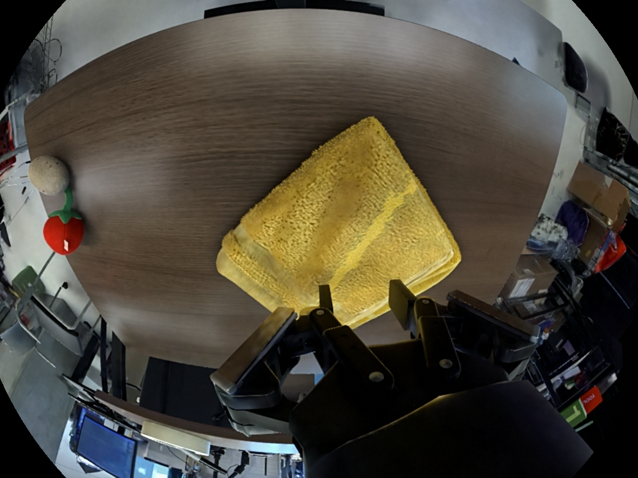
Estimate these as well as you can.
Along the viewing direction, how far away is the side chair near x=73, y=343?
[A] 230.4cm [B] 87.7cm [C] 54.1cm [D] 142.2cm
B

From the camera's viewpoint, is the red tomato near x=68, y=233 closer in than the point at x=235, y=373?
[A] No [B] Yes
A

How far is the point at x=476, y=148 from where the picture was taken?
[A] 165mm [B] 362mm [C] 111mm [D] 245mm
A

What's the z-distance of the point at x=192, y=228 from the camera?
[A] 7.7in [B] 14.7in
A

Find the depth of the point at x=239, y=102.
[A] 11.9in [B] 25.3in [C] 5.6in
C

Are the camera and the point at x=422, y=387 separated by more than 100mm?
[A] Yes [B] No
B

